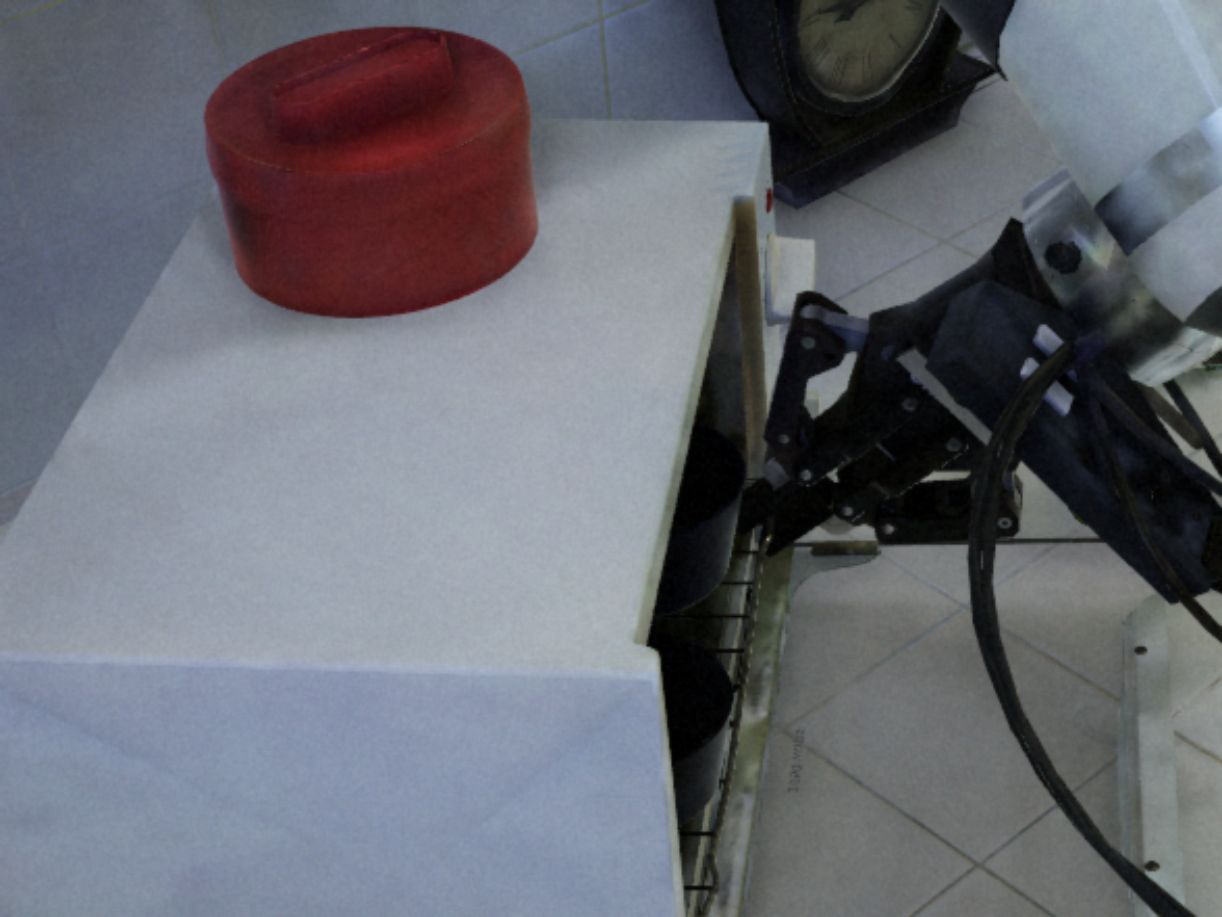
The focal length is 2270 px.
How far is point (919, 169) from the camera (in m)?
1.324
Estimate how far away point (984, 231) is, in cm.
126.5
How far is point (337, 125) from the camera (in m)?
0.826
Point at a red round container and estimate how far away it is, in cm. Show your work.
Pixel: (441, 136)
Edge pixels: (218, 189), (531, 154)
Size in pixels = sqrt((531 - 218)^2 + (189 - 154)^2) = 315 px
True size: about 11.4 cm
Distance = focal length * true size / size in pixels = 2270 * 11.4 / 315 = 82.2 cm
